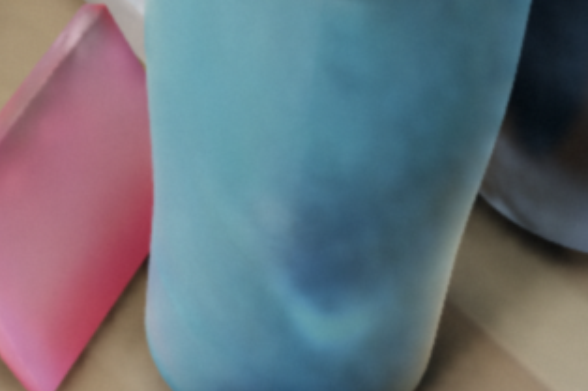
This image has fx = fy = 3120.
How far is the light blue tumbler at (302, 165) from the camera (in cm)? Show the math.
Real size ≈ 7.4 cm
Opposite edges: (153, 165), (486, 165)
Size in pixels = 486 - 153 = 333 px
Distance = focal length × real size / size in pixels = 3120 × 7.4 / 333 = 69.3 cm
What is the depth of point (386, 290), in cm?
70.1
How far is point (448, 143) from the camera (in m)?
0.66
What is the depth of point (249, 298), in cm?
70.4
